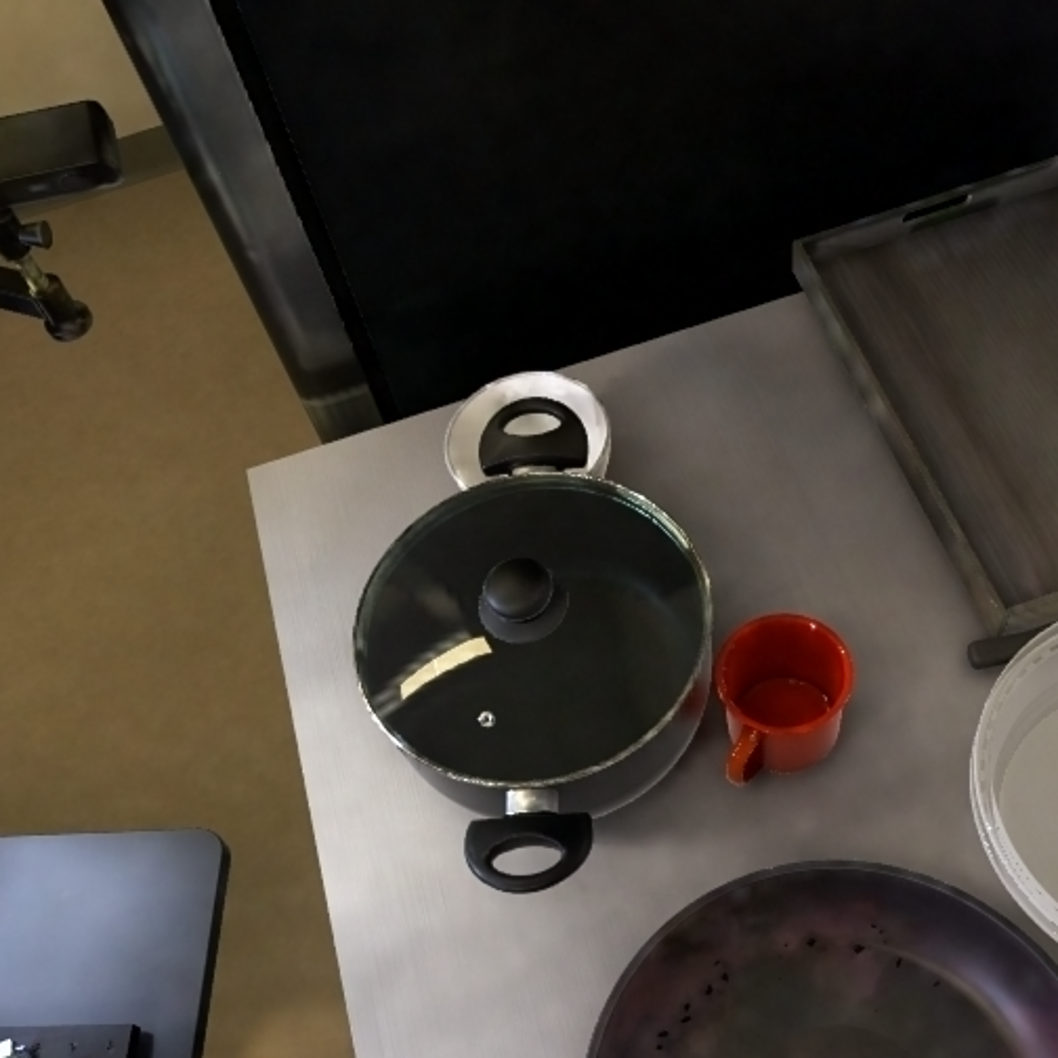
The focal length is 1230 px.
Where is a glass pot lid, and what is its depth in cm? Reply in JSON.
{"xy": [513, 593], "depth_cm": 78.7}
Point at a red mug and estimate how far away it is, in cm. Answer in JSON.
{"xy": [794, 676], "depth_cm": 90.2}
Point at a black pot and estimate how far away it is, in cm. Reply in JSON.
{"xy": [534, 823], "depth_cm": 76.2}
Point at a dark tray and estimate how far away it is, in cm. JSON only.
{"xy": [993, 381], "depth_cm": 100.5}
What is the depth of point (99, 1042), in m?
0.789
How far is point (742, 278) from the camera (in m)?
1.150
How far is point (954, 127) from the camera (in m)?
1.069
